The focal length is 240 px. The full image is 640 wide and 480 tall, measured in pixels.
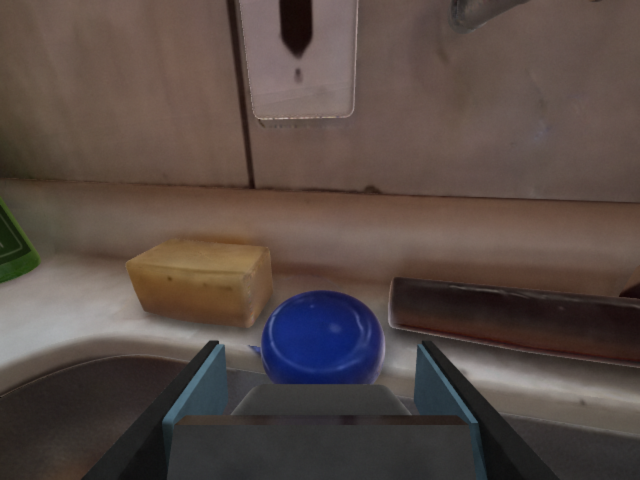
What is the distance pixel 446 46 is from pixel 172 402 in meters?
0.244

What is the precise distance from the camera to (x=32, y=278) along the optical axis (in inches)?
8.99

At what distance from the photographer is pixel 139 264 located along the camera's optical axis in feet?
0.553

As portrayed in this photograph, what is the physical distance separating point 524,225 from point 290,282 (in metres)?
0.198

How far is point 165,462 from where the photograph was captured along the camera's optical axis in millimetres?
70

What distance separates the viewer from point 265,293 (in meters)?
0.189

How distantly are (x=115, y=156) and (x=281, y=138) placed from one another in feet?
0.574

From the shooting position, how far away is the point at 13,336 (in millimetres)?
167

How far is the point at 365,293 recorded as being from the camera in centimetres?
21.0

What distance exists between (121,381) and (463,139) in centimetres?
32.0

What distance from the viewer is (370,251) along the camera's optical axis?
214 mm

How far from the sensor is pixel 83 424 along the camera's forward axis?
0.178m

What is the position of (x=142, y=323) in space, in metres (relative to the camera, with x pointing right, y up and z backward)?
(-0.131, -0.062, -0.178)

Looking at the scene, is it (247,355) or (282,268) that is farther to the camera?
(282,268)

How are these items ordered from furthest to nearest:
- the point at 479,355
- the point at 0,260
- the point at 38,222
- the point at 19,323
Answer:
the point at 38,222
the point at 0,260
the point at 19,323
the point at 479,355

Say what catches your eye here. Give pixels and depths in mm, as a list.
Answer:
- yellow soap bar [179,289]: 165 mm
- dark brown utensil [472,304]: 146 mm

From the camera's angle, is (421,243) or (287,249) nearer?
(421,243)

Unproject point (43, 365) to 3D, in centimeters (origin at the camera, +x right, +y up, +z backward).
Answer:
(-18.0, -8.2, -15.7)
